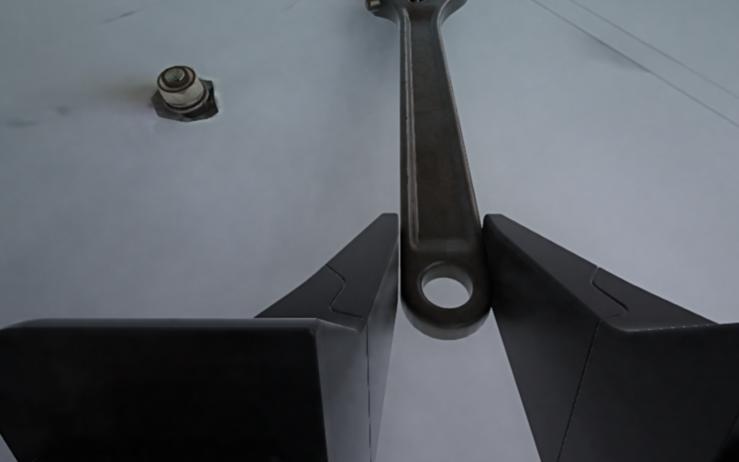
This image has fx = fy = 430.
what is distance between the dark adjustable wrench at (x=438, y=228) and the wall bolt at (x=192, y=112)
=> 13.8 cm
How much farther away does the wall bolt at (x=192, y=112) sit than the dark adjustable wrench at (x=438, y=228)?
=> 8.6 cm
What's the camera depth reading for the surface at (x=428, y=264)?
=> 9.9 cm
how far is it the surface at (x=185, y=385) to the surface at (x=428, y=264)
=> 6.8 cm
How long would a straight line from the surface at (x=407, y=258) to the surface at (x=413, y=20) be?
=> 12.2 cm
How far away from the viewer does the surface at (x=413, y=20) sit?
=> 17.6 cm
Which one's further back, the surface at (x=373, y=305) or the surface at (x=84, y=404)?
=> The surface at (x=373, y=305)
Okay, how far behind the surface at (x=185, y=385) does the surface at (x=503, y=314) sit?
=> 5.3 cm
